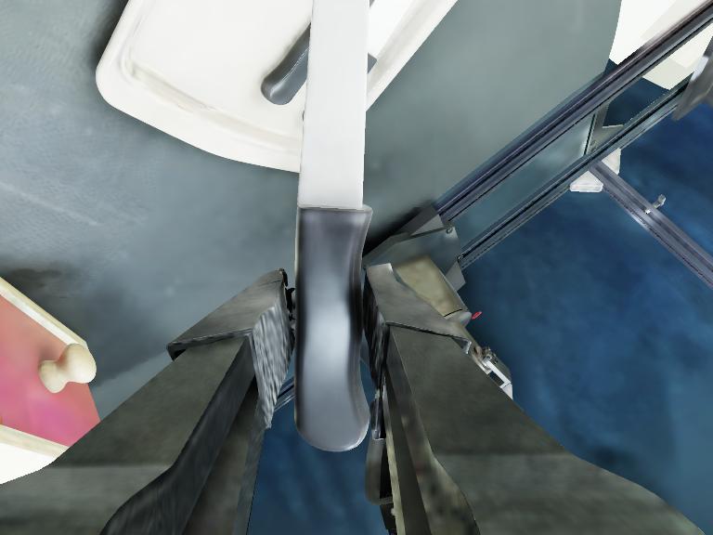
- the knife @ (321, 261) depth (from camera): 0.090 meters
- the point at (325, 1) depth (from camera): 0.082 meters
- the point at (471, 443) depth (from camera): 0.053 meters
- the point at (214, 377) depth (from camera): 0.068 meters
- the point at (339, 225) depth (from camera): 0.089 meters
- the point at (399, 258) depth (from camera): 0.465 meters
